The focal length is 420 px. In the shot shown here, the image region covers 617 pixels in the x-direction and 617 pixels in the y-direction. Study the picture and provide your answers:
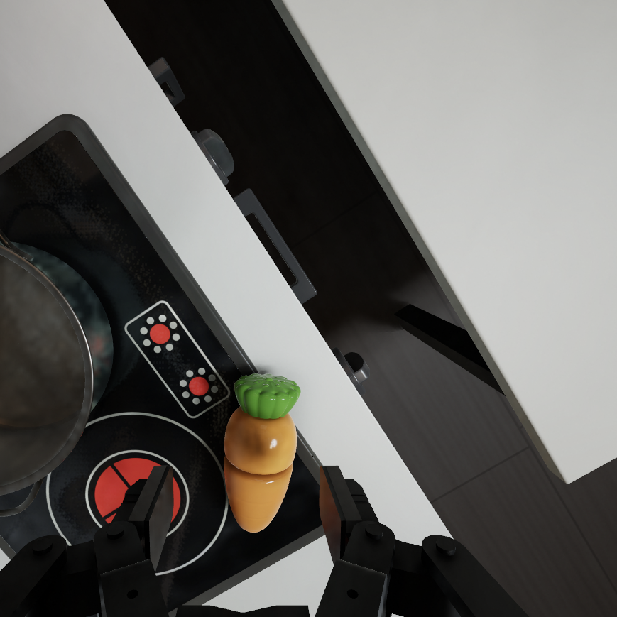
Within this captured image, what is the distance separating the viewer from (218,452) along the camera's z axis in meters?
0.236

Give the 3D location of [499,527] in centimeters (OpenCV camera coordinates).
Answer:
(38.7, 45.9, 94.4)

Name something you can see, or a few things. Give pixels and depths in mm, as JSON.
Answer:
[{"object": "oven door", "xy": [246, 198], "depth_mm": 377}]

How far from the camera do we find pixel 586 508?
3.151 feet

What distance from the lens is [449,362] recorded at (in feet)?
2.818

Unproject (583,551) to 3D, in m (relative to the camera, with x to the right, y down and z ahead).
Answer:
(0.566, 0.513, 0.980)

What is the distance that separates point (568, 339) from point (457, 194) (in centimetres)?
15.7

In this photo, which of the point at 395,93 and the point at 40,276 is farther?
the point at 395,93

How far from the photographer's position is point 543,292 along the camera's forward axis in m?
0.376

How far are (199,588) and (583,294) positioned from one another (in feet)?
1.208

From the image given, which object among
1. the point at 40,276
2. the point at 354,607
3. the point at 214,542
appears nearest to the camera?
the point at 354,607

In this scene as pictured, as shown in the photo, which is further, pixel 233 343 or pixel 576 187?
pixel 576 187

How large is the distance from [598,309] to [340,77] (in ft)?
0.935

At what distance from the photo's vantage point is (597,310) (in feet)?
1.265

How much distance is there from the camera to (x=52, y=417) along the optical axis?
0.714ft

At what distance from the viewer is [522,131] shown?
0.349 meters

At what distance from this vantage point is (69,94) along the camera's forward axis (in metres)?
0.195

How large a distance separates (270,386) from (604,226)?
0.320 meters
